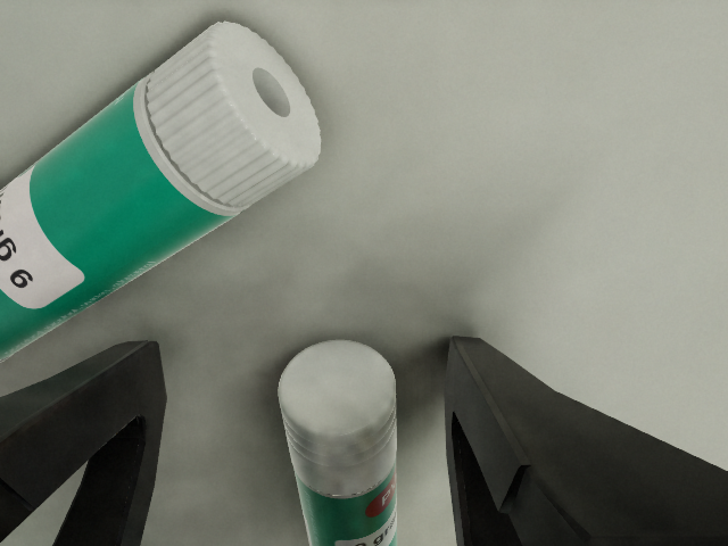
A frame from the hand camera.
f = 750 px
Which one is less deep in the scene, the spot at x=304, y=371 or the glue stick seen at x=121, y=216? The glue stick seen at x=121, y=216.
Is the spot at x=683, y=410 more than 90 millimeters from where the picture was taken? Yes.
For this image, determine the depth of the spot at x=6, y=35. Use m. 0.093 meters.
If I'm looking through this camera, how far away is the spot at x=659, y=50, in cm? 9.3 centimeters.
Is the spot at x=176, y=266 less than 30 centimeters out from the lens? Yes.
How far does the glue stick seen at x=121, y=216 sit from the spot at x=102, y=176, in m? 0.005 meters.
